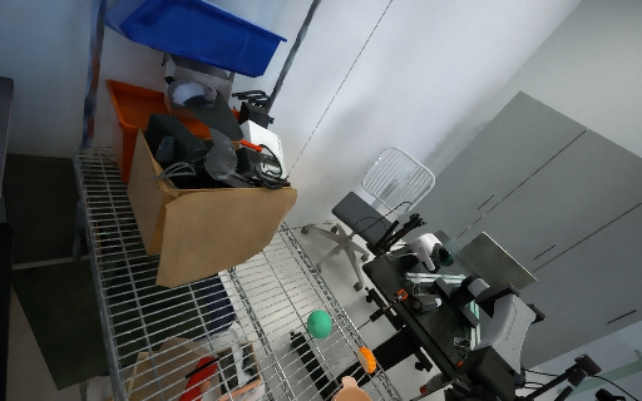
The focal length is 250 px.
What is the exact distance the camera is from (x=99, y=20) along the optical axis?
55.2 cm

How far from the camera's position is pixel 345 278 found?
2.010m

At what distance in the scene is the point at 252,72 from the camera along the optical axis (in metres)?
0.721

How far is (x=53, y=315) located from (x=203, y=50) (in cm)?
80.0

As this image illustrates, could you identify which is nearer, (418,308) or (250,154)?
(250,154)

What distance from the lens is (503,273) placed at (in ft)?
4.343

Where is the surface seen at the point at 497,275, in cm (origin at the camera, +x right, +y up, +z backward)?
(93.3, -39.5, -134.9)

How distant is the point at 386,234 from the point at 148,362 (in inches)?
31.14

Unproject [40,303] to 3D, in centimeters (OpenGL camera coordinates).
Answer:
(-75.3, -27.8, -68.4)

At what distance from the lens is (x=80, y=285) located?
2.509 feet

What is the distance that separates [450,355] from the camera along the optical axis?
81.6 cm

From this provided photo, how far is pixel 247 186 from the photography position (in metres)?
0.693

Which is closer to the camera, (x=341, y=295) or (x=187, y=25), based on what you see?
(x=187, y=25)

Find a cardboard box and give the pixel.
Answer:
(210, 227)

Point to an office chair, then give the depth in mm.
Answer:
(344,212), 1770 mm

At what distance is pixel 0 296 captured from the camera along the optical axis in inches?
27.30

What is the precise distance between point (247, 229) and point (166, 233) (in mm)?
203

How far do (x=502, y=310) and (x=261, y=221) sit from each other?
62.1 centimetres

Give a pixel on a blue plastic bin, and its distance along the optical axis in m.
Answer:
[201, 30], 0.595 m

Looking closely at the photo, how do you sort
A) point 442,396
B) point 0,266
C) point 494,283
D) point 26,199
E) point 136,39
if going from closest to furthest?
point 136,39 < point 0,266 < point 26,199 < point 494,283 < point 442,396
